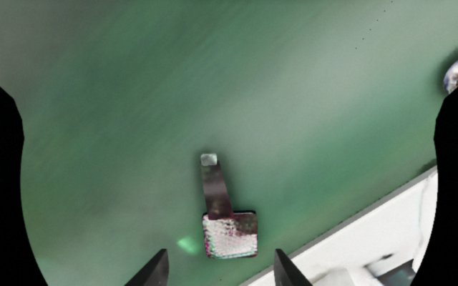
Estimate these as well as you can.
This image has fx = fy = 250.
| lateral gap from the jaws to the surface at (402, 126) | 94 millimeters to the right. |
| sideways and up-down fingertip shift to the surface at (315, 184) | 54 millimeters to the right, 26 millimeters up. |
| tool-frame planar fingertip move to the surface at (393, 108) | 87 millimeters to the right, 71 millimeters up. |
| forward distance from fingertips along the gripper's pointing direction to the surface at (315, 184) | 28 millimeters. |
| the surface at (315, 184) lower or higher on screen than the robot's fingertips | Higher. |
